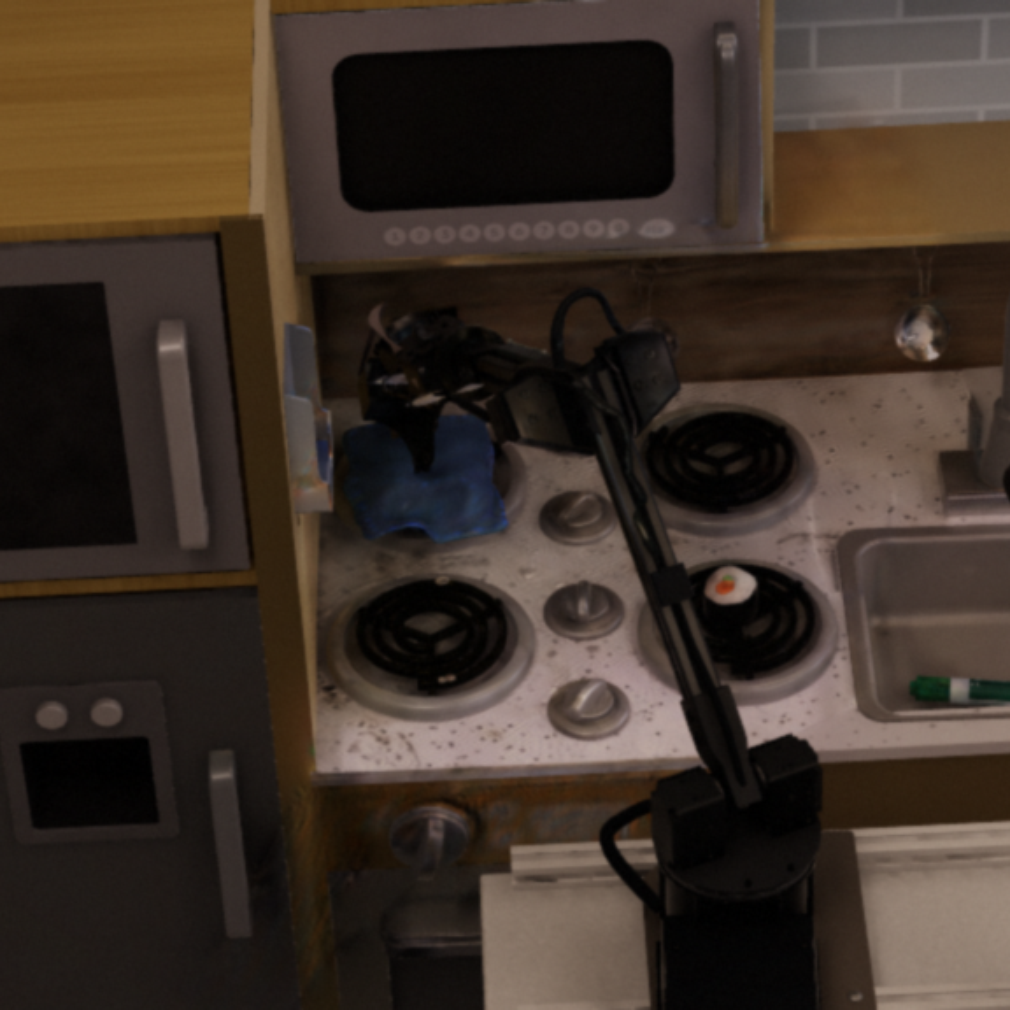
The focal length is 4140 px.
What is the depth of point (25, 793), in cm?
269.0
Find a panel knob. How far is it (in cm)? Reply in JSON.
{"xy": [412, 835], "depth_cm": 272.0}
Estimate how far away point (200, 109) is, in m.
2.478
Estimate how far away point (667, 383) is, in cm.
244.1
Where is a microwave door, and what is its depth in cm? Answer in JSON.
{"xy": [651, 113], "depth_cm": 264.2}
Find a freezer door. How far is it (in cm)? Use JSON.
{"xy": [32, 426], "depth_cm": 249.0}
